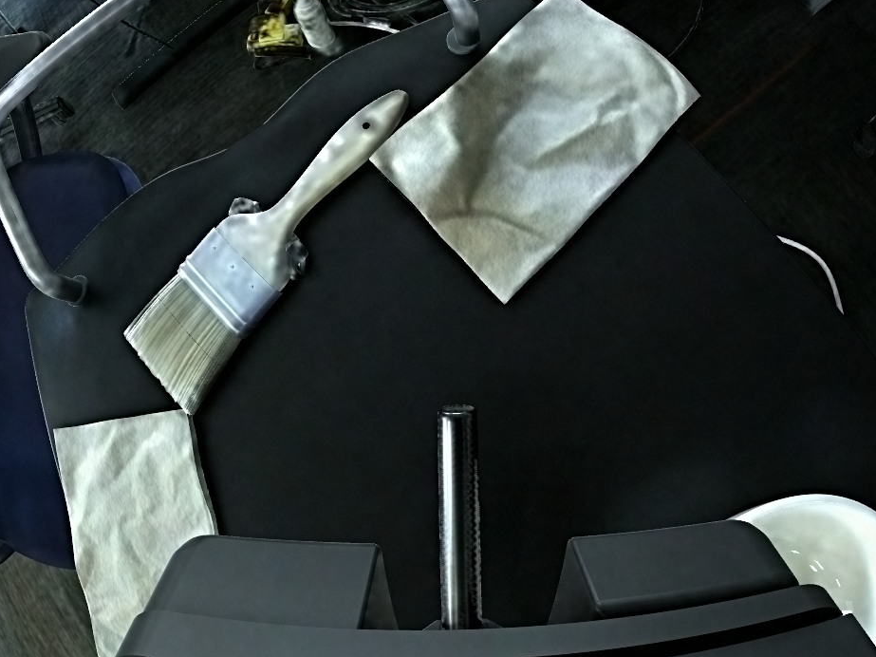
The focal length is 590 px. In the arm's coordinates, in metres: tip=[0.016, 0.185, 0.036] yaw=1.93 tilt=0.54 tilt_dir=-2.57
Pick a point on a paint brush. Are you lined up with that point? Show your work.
Paint brush: pixel (251, 246)
Where the gripper would land: (486, 543)
Offset right in the image ≈ -0.120 m
Offset up in the image ≈ 0.150 m
Image right, in the arm's axes = (cos(yaw), sin(yaw)) = (cos(1.93), sin(1.93)) = (-0.352, 0.936)
Image up, in the arm's axes = (-sin(yaw), cos(yaw)) = (-0.936, -0.352)
Move = offset right × image right + offset up × image up = -0.120 × (-0.352, 0.936) + 0.150 × (-0.936, -0.352) = (-0.098, -0.165) m
Goal = tip + move = (0.016, 0.185) + (-0.098, -0.165) = (-0.082, 0.020) m
Length of the move = √((-0.098)² + (-0.165)²) = 0.192 m
Lined up (within 0.02 m)? 0.192 ≥ 0.02, so no
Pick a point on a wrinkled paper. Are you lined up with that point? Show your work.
Wrinkled paper: pixel (581, 78)
Where the gripper would land: (486, 543)
Offset right in the image ≈ 0.057 m
Offset up in the image ≈ 0.238 m
Image right, in the arm's axes = (cos(yaw), sin(yaw)) = (cos(1.93), sin(1.93)) = (-0.352, 0.936)
Image up, in the arm's axes = (-sin(yaw), cos(yaw)) = (-0.936, -0.352)
Move = offset right × image right + offset up × image up = 0.057 × (-0.352, 0.936) + 0.238 × (-0.936, -0.352) = (-0.243, -0.030) m
Goal = tip + move = (0.016, 0.185) + (-0.243, -0.030) = (-0.227, 0.155) m
Length of the move = √((-0.243)² + (-0.030)²) = 0.245 m
Lined up (within 0.02 m)? 0.245 ≥ 0.02, so no
